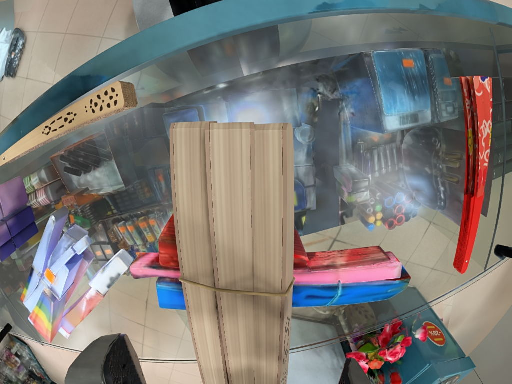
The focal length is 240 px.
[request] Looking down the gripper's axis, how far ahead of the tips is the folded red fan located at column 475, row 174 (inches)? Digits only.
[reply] 3.5
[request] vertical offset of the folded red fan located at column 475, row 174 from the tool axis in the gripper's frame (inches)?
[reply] 3.7 up
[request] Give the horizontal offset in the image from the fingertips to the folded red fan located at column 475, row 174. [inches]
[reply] 9.5 right
